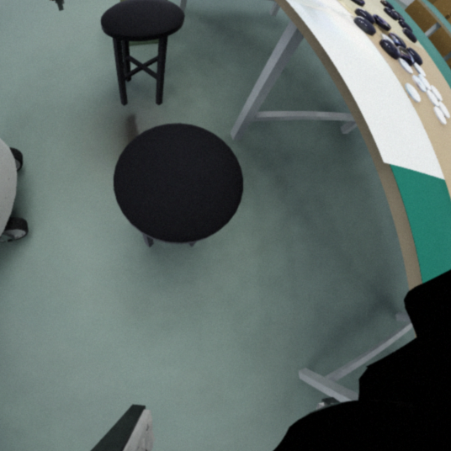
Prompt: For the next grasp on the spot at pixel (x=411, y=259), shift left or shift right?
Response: right

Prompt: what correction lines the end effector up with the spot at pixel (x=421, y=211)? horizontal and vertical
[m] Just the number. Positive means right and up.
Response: (0.329, 0.153)

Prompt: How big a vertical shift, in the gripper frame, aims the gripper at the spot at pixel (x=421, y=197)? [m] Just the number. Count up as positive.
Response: 0.179

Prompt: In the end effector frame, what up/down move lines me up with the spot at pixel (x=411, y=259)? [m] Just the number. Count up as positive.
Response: 0.079

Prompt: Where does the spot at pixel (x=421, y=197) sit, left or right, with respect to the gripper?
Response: right

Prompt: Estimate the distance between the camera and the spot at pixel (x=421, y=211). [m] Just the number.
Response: 0.310

